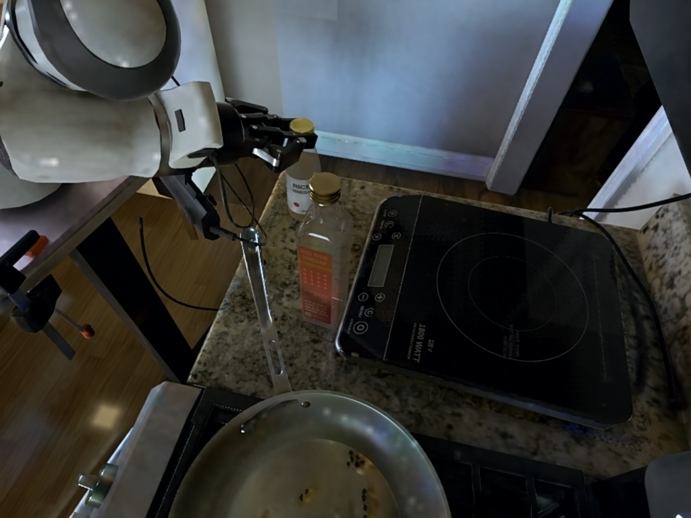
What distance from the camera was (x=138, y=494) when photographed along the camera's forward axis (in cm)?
45.9

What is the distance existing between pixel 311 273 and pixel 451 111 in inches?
63.42

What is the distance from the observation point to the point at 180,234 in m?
1.837

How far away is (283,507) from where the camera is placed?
0.446 meters

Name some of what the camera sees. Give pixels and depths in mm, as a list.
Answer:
- stovetop (482, 461): 490 mm
- vinegar bottle (325, 270): 484 mm
- induction cooker (510, 276): 593 mm
- stove knob (98, 490): 461 mm

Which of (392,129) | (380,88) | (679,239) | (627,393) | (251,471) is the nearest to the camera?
(251,471)

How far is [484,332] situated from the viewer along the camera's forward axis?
1.771ft

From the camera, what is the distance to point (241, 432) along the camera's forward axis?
457mm

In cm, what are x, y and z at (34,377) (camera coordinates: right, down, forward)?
(-106.1, 40.4, 145.2)

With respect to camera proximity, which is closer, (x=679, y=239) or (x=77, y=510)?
(x=77, y=510)

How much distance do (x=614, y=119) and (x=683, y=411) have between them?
153.8 centimetres

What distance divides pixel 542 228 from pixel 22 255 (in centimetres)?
77.4

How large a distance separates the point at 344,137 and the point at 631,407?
1806 millimetres

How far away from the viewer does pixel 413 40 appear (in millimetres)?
1666

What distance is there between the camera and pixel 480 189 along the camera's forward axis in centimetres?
206.9

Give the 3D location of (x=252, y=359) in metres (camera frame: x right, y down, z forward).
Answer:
(-0.125, 0.135, 0.574)

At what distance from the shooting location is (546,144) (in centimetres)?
186.5

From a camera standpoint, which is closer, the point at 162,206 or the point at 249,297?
the point at 249,297
